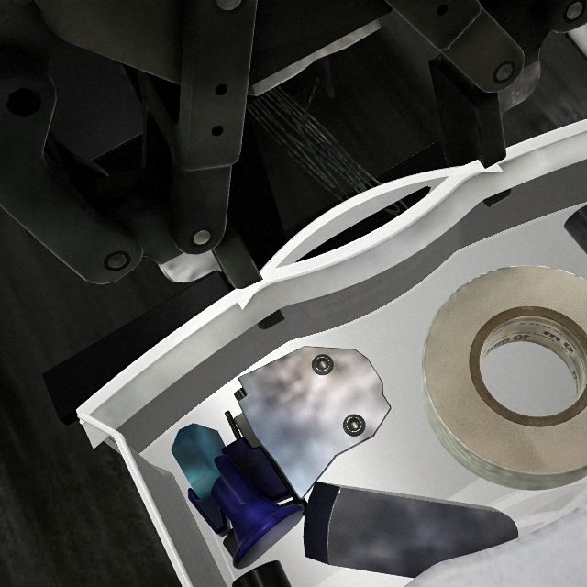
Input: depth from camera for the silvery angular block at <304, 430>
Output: 23.0 centimeters
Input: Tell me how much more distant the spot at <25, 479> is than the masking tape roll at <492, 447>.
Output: 103.6 centimeters
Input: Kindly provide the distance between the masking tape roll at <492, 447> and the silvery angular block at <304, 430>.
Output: 4.7 centimeters
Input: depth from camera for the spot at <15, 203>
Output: 17.0 centimeters
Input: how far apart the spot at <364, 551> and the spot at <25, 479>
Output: 112.6 centimeters
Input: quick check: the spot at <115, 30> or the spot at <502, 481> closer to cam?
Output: the spot at <115, 30>
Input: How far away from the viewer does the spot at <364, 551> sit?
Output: 21.4 centimeters
